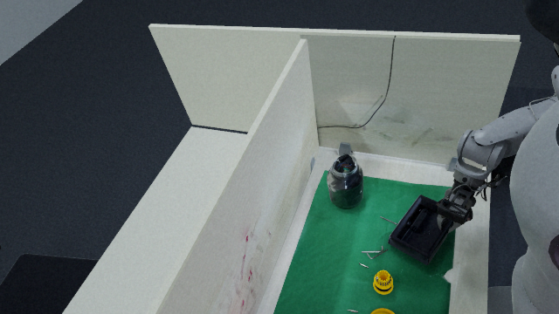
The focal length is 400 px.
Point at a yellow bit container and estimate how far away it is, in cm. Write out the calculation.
Pixel: (382, 274)
Endpoints: (383, 270), (383, 294)
Span in pixels = 294 - 270 = 24 px
True span ≈ 6.5 cm
Depth = focal length × true span / span in pixels = 400 × 6.5 / 24 = 108.3 cm
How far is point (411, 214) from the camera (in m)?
1.165
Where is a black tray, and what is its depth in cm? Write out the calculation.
Pixel: (422, 222)
Endpoints: (403, 216), (442, 242)
Span in pixels = √((442 - 403)² + (242 - 216)²) = 47 px
True span ≈ 12.4 cm
Depth = focal length × true span / span in pixels = 400 × 12.4 / 47 = 105.5 cm
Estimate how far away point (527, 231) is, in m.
0.637
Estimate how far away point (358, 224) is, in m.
1.217
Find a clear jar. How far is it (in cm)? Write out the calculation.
Pixel: (346, 192)
Endpoints: (326, 181), (363, 181)
Span in pixels = 363 - 326 = 37 px
True span ≈ 10.8 cm
Depth = focal length × true span / span in pixels = 400 × 10.8 / 37 = 116.8 cm
